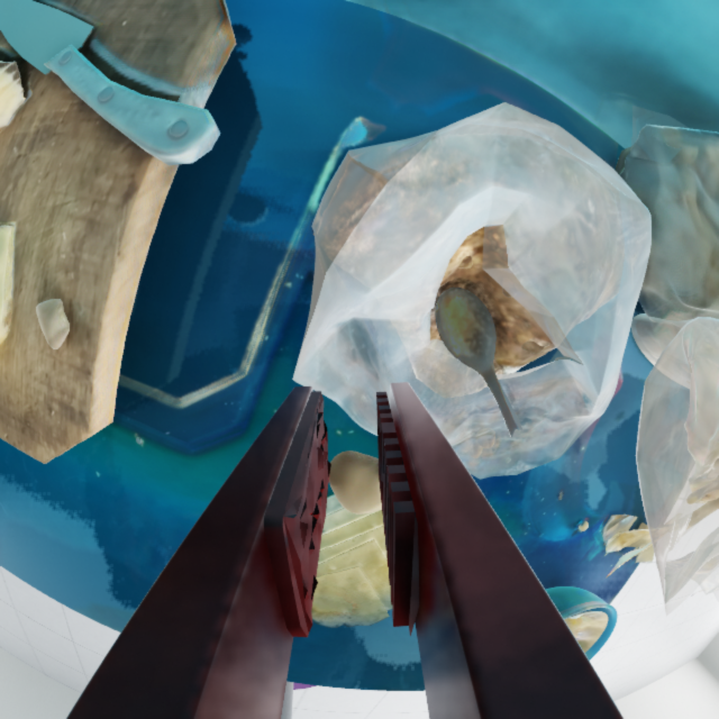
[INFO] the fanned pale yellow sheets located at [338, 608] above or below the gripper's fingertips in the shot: Below
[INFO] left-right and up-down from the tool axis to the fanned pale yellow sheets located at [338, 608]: 1.2 cm left, 17.5 cm down
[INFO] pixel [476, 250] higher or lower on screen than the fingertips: Higher
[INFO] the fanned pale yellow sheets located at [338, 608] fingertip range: 19.8 cm
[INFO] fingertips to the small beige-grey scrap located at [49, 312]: 11.6 cm
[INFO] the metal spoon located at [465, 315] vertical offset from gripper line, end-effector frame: 1.6 cm up
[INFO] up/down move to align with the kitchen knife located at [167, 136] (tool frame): 8.0 cm up
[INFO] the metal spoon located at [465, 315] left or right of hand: Right
